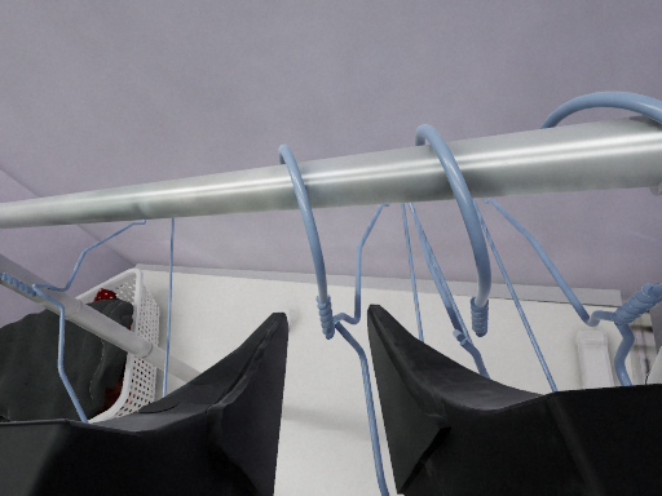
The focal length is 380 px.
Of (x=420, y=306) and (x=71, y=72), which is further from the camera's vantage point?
(x=420, y=306)

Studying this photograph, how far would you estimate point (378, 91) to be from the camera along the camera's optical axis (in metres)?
0.393

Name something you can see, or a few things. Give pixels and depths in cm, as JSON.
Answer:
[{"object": "blue hanger", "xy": [317, 256], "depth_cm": 11.5}]

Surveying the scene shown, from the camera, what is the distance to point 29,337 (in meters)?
0.735

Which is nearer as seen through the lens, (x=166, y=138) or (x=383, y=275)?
(x=166, y=138)

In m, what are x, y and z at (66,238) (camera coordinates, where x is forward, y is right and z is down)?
(0.952, -0.670, -0.025)

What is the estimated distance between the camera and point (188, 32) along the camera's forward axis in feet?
1.323

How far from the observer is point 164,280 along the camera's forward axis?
3.188ft

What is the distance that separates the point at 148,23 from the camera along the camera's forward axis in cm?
40.9

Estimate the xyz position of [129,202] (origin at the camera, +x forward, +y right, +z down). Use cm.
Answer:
(15.7, -8.4, -1.9)

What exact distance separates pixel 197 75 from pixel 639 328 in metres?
0.671

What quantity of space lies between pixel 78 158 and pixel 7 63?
7.23 inches

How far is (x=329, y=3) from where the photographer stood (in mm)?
335

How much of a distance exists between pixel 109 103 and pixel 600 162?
62.2cm

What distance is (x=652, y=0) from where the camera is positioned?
0.270 meters

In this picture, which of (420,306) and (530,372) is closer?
(530,372)

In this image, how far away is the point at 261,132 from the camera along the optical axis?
49.3cm

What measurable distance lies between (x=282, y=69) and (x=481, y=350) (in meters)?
0.473
